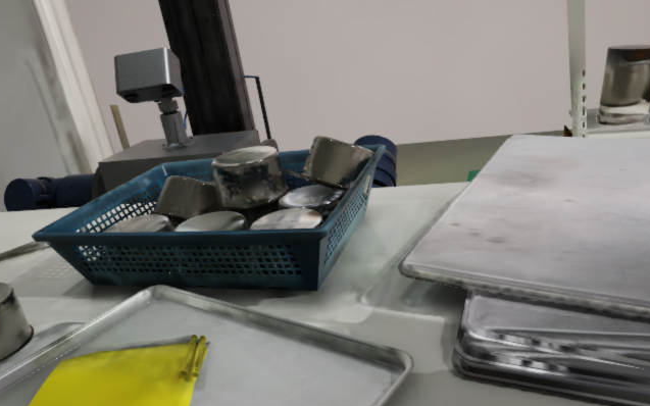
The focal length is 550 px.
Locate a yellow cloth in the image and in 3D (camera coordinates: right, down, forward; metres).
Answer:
(162, 397), at (-0.119, 0.143, 0.408)

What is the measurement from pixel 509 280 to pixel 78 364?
1.204 ft

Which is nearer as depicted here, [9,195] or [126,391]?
[126,391]

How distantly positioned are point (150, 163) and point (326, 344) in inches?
30.48

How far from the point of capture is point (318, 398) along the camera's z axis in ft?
1.274

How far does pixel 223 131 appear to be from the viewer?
1353mm

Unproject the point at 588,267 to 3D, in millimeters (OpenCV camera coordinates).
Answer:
(209, 52, 437)

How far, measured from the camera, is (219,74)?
1.300 metres

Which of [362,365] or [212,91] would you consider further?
[212,91]

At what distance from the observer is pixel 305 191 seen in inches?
25.84

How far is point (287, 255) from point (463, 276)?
162 millimetres

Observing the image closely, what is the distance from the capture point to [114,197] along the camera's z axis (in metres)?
0.708

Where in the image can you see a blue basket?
(68,244)

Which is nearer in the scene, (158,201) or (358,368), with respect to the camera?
(358,368)

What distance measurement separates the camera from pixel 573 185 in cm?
59.8

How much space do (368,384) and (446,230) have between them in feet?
0.629

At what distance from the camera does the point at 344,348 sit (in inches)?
16.92

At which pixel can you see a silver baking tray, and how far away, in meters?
[608,229], 0.493 meters

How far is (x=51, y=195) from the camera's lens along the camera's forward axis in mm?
1267

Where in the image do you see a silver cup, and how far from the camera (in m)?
[263,179], 0.629 m

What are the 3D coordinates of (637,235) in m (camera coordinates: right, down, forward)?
(0.271, 0.028, 0.476)
